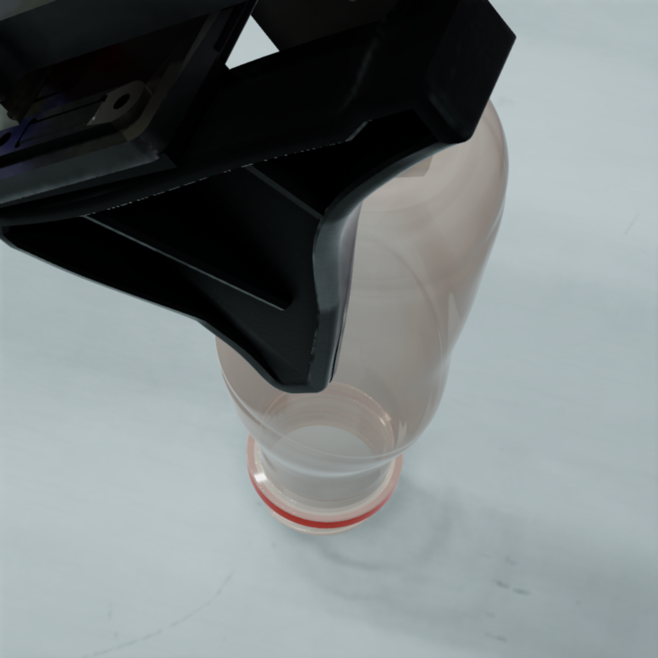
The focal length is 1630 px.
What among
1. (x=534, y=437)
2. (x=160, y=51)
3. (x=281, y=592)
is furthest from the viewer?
(x=534, y=437)

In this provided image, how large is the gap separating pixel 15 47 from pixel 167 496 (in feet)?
0.660

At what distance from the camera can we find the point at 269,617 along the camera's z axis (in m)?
0.420

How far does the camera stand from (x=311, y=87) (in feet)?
0.764

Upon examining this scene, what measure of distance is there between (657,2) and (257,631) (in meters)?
0.269

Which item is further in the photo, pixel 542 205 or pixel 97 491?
pixel 542 205

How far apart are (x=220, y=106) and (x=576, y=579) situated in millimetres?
222

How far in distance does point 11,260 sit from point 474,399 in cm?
14.4

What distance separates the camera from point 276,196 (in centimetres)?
27.4

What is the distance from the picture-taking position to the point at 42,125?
0.874ft

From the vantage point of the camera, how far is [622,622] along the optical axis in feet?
1.384

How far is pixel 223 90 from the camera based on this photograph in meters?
0.251

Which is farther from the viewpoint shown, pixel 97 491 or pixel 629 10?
pixel 629 10

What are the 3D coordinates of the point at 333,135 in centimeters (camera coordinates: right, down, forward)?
(0.1, -2.7, 22.4)

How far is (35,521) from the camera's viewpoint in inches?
17.13

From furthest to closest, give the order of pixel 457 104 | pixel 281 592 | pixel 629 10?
pixel 629 10, pixel 281 592, pixel 457 104

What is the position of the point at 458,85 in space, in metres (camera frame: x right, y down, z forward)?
(0.017, -0.032, 0.216)

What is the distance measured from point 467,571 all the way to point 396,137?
0.222 metres

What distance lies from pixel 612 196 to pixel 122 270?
0.247 meters

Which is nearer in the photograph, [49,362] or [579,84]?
[49,362]

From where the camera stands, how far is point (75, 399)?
0.458 meters

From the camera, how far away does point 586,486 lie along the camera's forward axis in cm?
44.6

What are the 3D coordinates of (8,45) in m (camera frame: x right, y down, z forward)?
(-0.051, -0.045, 0.261)
